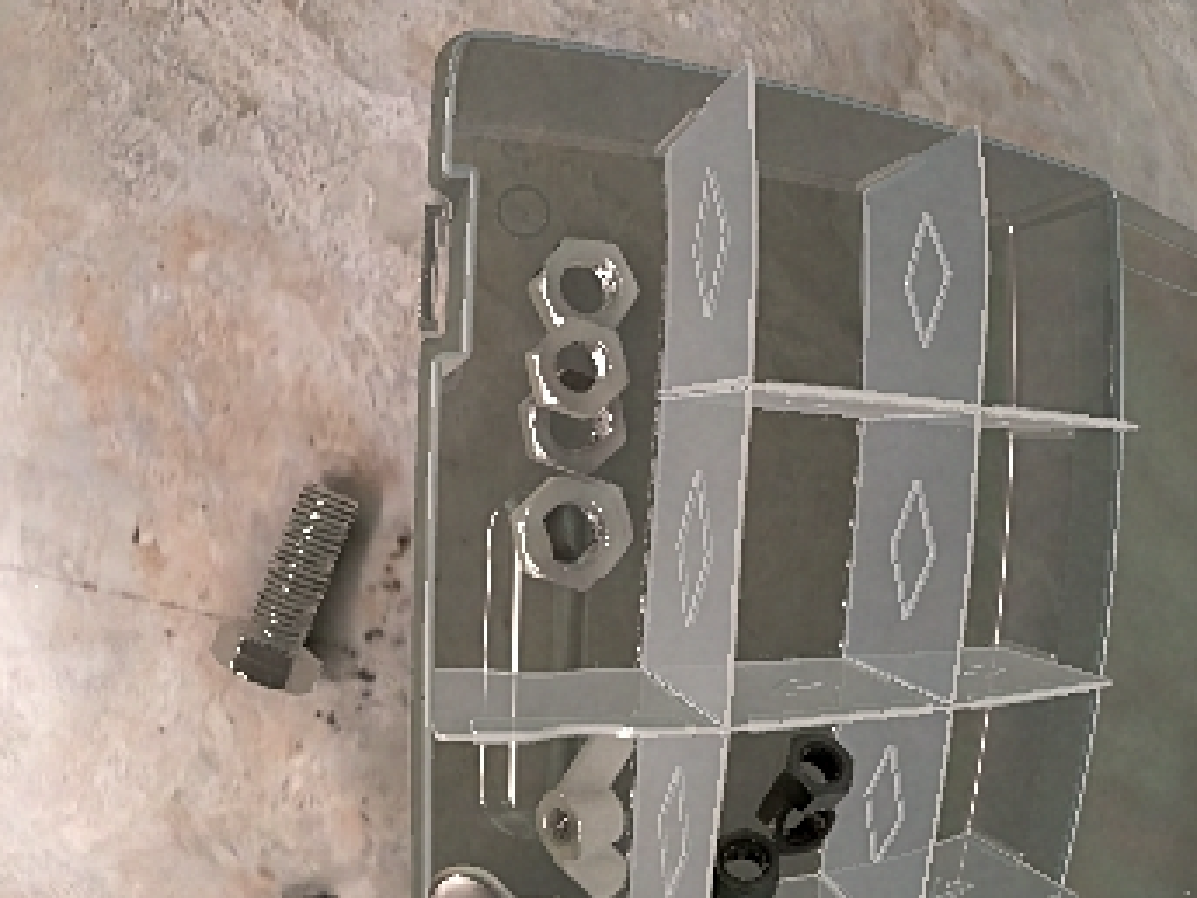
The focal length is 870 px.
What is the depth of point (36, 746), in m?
0.196
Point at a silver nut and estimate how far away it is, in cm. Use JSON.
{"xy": [607, 259], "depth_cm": 21.3}
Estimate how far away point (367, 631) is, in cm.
21.8
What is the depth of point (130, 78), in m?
0.195
